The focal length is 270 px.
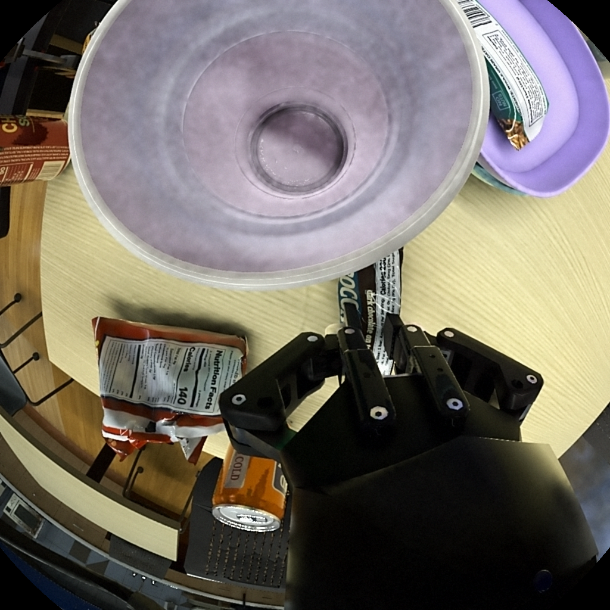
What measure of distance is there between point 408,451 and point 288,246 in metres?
0.07

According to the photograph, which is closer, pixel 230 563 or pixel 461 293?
pixel 461 293

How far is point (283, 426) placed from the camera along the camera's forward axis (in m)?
0.09

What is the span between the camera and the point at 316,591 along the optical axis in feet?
0.09

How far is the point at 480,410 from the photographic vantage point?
0.245 ft

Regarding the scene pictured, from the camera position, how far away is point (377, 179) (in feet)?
0.23

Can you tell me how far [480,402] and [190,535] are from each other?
530 mm

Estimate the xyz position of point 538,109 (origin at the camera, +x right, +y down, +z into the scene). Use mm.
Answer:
(144, -120, 88)

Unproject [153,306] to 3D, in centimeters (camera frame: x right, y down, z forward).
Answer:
(-12.7, 0.1, 20.2)

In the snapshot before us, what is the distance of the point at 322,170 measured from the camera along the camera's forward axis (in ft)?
0.47

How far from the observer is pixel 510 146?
11.7 cm

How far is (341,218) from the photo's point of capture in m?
0.07

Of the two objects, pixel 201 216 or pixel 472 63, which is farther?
pixel 201 216

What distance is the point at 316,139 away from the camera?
136mm

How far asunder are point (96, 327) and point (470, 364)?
0.26 metres

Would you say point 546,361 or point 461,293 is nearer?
point 461,293

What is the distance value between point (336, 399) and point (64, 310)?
299 mm

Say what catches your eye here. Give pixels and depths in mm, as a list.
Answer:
- chair (20, 399): 830 mm
